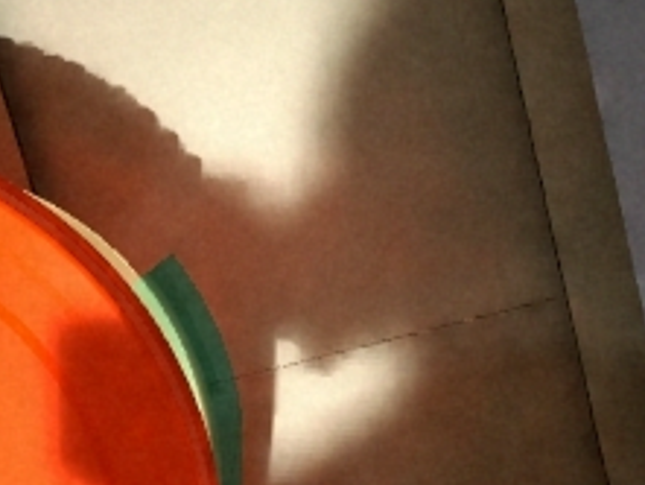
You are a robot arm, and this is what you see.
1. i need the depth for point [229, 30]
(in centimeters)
About 28.9 cm.
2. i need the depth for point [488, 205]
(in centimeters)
About 29.2 cm.
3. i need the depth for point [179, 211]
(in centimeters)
About 29.3 cm.
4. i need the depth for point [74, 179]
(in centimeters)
About 29.3 cm.
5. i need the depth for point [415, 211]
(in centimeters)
About 29.2 cm.
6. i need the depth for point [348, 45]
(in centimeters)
About 28.8 cm.
